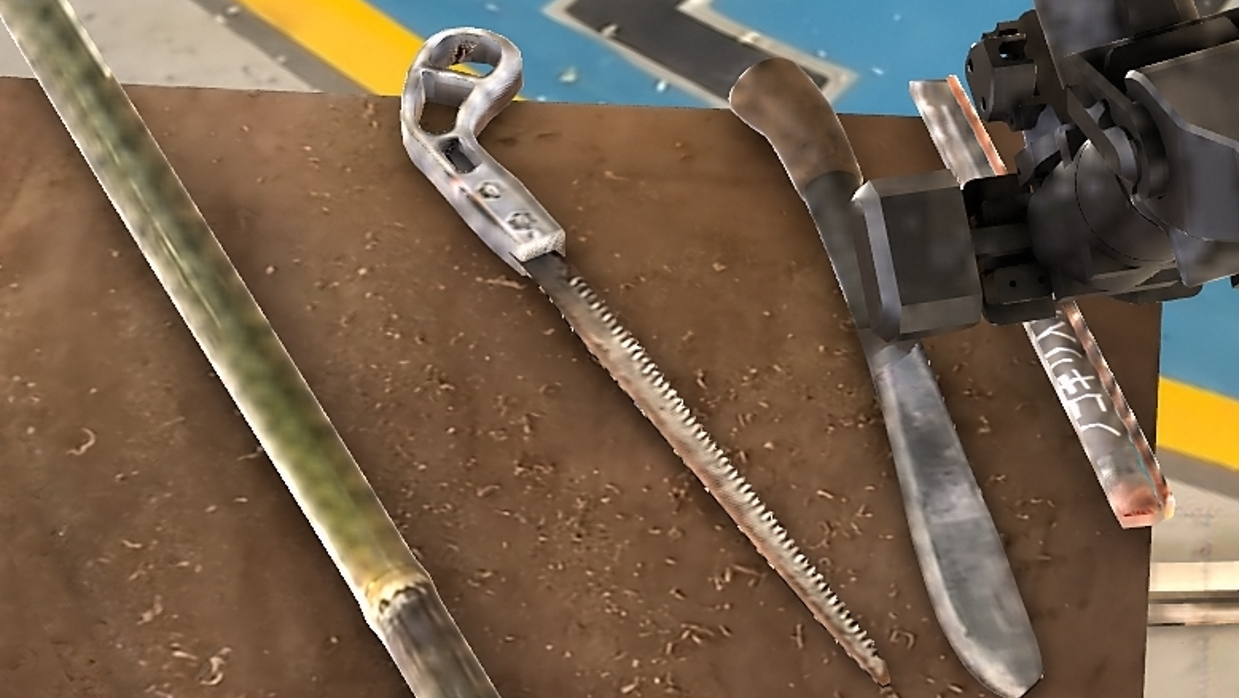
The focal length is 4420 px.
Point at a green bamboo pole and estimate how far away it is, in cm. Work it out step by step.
Location: (66, 48)
Edge pixels: (320, 538), (380, 502)
Apparent size = √((380 − 320)² + (538 − 502)²) = 70 px
Actual size ≈ 2.8 cm
Depth = focal length × actual size ÷ apparent size = 4420 × 2.8 ÷ 70 = 176.8 cm
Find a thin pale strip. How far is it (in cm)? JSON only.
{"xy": [1169, 584], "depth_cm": 275.9}
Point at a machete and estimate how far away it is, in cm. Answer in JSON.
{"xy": [906, 380], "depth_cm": 179.8}
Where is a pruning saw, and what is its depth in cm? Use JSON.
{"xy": [531, 228], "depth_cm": 185.3}
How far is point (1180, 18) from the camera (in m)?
1.63
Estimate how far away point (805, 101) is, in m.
1.90
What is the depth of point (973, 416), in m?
1.80
